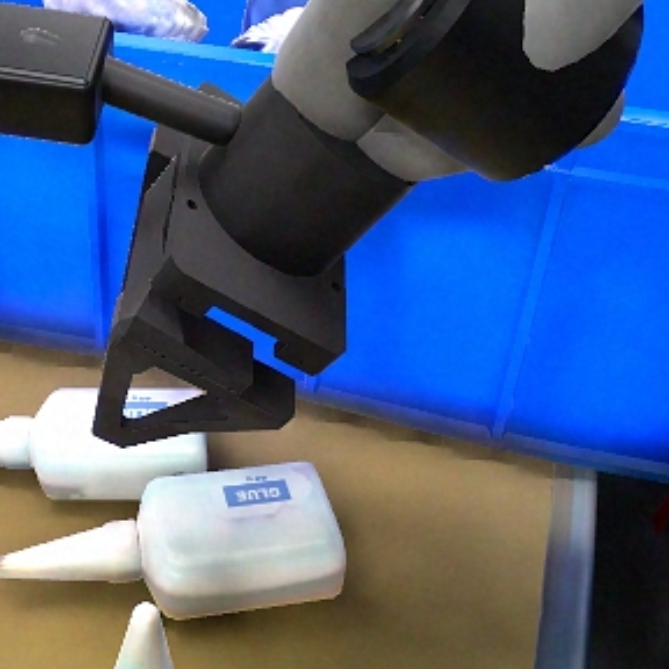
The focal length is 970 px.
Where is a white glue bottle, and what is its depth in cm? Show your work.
Position in the image: (263, 542)
Edges: (141, 551), (339, 529)
Apparent span = sqrt((339 - 141)^2 + (551 - 529)^2) = 199 px
Physical span: about 8.0 cm
Distance from the camera = focal length * physical span / apparent span = 970 * 8.0 / 199 = 39.0 cm
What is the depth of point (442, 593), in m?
0.41
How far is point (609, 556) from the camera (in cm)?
151.1
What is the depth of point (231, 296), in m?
0.29
